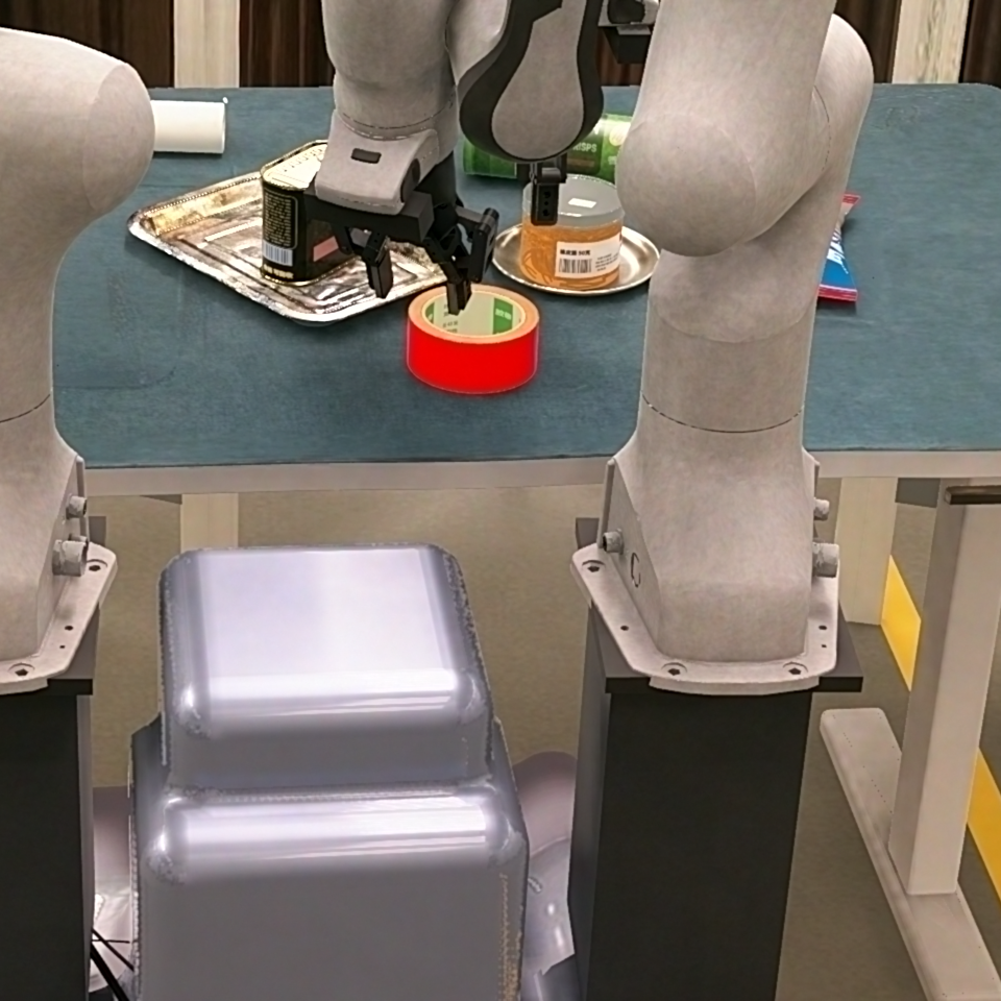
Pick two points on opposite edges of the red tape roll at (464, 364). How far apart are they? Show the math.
Real size: about 10.0 cm
Edges: (407, 338), (537, 338)
Size in the image = 537 - 407 = 130 px
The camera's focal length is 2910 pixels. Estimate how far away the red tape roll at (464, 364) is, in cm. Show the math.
Distance = focal length * real size / size in the image = 2910 * 10.0 / 130 = 223.8 cm
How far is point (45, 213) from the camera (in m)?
1.77
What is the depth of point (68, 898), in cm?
203.2
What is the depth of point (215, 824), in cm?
182.3
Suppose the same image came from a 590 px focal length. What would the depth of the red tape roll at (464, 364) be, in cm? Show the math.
Distance = focal length * real size / size in the image = 590 * 10.0 / 130 = 45.4 cm
